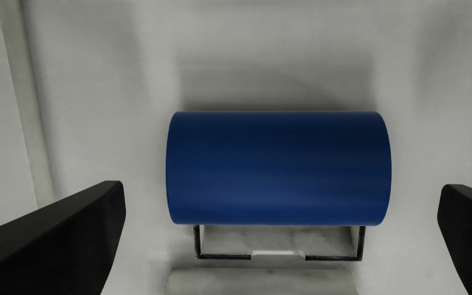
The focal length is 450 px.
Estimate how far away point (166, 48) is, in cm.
13.6
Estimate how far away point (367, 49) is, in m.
0.13
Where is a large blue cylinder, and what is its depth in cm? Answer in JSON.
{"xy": [254, 180], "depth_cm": 11.5}
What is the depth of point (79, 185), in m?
0.15
